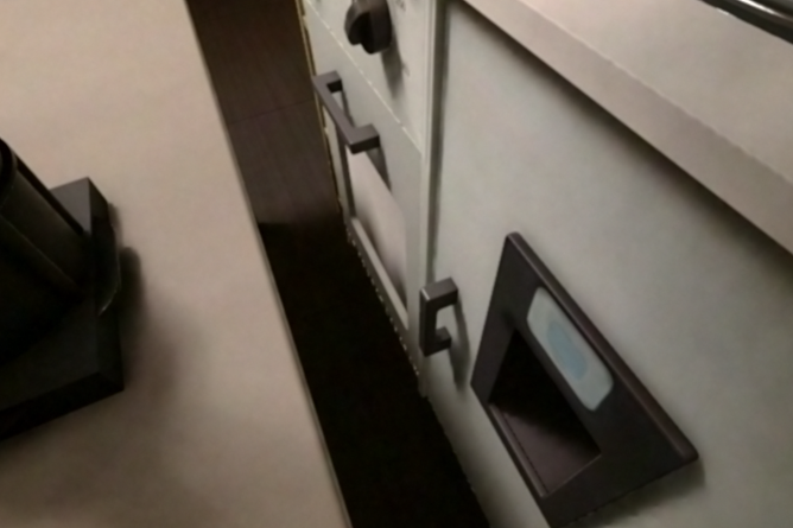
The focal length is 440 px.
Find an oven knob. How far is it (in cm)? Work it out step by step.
Pixel: (362, 18)
Edges: (345, 18), (391, 18)
Apparent size = 391 - 345 = 46 px
Actual size ≈ 2.8 cm
Distance = focal length · actual size / apparent size = 440 · 2.8 / 46 = 26.8 cm
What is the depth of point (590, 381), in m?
0.18
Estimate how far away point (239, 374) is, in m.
0.20
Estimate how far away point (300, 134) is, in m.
1.02
